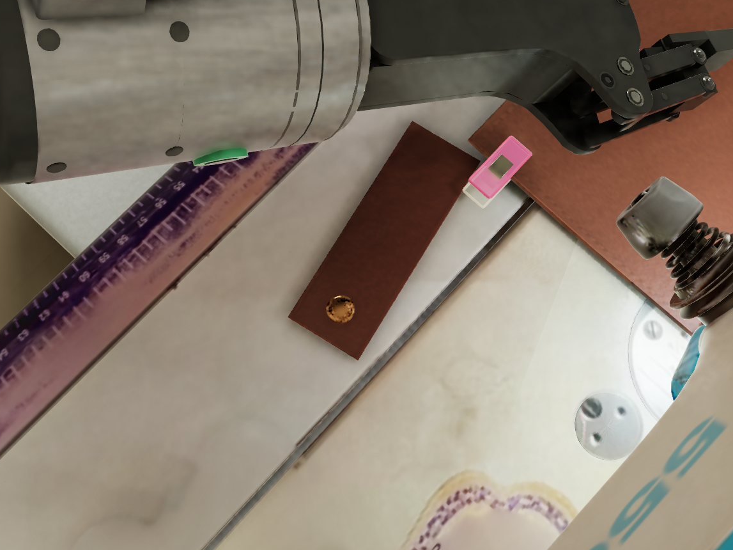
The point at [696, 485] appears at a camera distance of 10.9 cm.
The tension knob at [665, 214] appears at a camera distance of 17.6 cm.
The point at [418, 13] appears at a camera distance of 20.7 cm.
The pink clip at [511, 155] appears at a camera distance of 30.1 cm.
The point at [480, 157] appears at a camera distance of 31.5 cm.
